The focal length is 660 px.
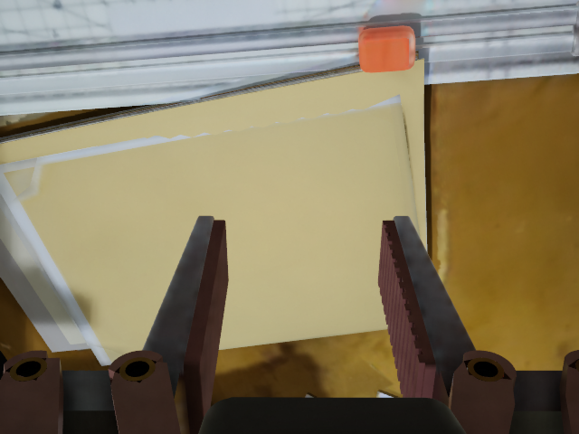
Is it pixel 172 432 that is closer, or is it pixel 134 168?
pixel 172 432

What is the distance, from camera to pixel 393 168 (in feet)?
1.091

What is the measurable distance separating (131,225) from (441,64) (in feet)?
0.600

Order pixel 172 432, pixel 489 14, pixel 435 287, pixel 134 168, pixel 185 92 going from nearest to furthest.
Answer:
pixel 172 432, pixel 435 287, pixel 489 14, pixel 185 92, pixel 134 168

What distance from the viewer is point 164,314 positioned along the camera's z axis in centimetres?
13.4

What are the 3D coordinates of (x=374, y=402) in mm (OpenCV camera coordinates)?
(8, 17, 61)

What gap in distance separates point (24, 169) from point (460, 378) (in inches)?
11.51

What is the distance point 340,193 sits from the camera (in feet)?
1.126

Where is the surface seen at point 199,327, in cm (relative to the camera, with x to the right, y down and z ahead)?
(-1.8, 2.2, 13.2)

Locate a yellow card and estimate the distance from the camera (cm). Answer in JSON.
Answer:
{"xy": [242, 105], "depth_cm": 31.4}

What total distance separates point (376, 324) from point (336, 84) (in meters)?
0.160

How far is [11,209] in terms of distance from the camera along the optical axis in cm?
36.1

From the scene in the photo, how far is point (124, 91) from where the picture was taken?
12.56 inches

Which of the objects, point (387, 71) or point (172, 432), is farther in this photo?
point (387, 71)

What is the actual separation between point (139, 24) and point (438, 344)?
22.7 cm

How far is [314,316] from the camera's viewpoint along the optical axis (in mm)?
396

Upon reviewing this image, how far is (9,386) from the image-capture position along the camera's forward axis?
0.356 ft

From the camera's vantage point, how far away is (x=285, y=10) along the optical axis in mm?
292
